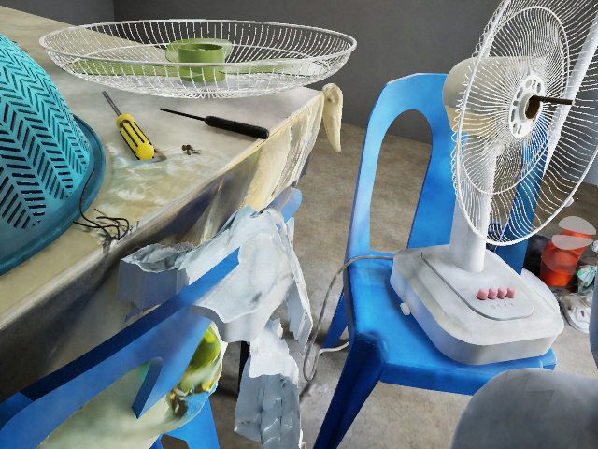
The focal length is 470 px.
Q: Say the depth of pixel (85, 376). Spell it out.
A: Two hundred seventy-one millimetres
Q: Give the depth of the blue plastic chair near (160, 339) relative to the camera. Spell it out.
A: Three hundred eighteen millimetres
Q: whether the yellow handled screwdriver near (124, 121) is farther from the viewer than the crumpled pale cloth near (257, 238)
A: Yes
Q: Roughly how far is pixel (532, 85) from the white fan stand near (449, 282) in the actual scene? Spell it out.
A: Three hundred forty-two millimetres
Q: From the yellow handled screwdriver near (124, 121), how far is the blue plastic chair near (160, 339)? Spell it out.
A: Three hundred eight millimetres
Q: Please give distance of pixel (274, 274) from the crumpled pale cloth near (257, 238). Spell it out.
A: Thirty-two millimetres
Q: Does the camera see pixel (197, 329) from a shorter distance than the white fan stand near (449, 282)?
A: Yes
